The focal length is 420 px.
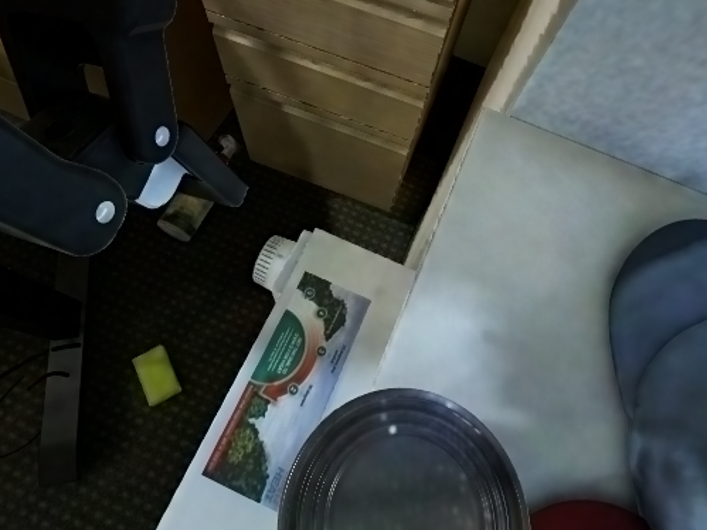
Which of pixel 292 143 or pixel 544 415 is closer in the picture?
pixel 544 415

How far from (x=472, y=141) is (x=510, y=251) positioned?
0.090 metres

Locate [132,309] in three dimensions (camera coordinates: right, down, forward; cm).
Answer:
(-52.3, 10.1, 103.1)

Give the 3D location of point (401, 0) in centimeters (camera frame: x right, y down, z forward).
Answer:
(6.3, -34.2, 52.0)

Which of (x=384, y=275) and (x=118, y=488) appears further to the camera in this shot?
(x=118, y=488)

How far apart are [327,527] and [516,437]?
0.156m

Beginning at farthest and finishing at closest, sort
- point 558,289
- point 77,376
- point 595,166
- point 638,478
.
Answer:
1. point 77,376
2. point 595,166
3. point 558,289
4. point 638,478

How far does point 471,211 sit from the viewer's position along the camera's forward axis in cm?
29.2

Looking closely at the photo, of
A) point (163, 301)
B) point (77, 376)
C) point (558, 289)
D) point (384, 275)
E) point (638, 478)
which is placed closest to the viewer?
point (638, 478)

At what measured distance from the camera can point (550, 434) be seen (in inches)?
9.84

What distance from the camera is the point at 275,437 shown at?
399 mm

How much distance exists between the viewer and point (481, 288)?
27.5 cm

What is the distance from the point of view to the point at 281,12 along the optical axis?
609 millimetres

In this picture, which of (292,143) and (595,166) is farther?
(292,143)

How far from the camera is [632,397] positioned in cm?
25.4

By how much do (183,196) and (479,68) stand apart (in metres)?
0.911

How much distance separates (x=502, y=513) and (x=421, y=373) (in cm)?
12.2

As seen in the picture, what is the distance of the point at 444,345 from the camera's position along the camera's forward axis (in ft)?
0.860

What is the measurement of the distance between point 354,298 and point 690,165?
302 millimetres

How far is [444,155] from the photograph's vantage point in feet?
4.034

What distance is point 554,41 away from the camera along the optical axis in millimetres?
254

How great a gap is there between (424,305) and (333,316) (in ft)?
0.596

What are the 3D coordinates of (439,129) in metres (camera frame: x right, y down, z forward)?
(0.267, -0.416, 1.258)
